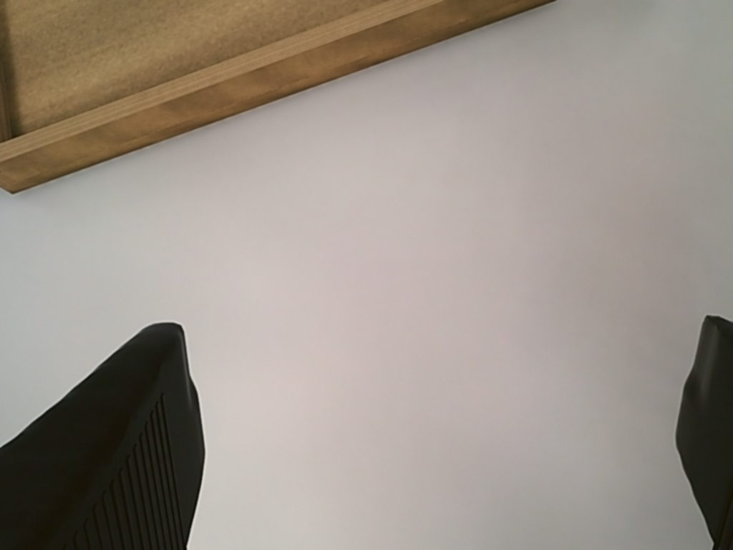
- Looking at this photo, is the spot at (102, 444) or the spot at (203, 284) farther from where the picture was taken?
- the spot at (203, 284)
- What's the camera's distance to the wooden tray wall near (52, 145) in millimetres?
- 311 mm
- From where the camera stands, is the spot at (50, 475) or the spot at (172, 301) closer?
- the spot at (50, 475)
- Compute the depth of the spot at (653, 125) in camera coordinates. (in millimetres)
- 285 mm
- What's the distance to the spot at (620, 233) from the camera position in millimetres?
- 277 mm
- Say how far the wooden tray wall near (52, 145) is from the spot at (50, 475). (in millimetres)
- 274 mm
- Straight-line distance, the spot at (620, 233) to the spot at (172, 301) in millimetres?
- 169 mm
